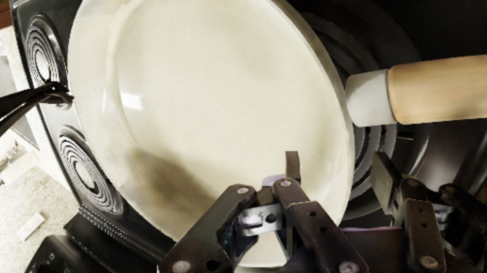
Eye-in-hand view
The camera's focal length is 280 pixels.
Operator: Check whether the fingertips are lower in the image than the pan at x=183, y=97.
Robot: Yes.
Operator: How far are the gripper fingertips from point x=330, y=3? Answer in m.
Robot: 0.108m.
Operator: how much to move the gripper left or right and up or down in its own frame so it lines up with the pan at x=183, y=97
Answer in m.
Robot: Left: 0.121m; up: 0.026m.
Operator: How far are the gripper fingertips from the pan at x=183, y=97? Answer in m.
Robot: 0.149m.
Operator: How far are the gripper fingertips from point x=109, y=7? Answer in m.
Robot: 0.228m.
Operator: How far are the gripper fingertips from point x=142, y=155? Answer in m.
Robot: 0.248m.
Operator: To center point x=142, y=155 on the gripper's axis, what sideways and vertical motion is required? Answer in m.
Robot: Left: 0.205m; down: 0.052m.
